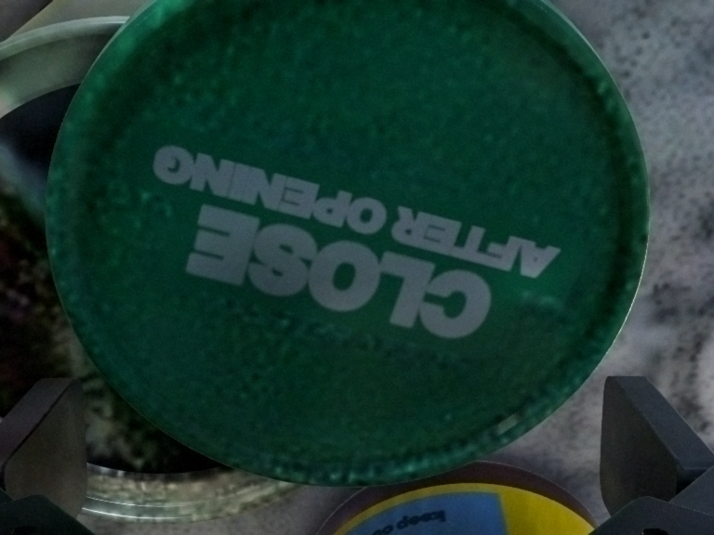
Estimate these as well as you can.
the green lid at [356, 160] depth value: 139 mm
estimated depth of the spot at [122, 445]: 176 mm
the spot at [337, 325] → the green lid at [356, 160] length: 26 mm
distance from camera to the spot at [75, 459]: 161 mm
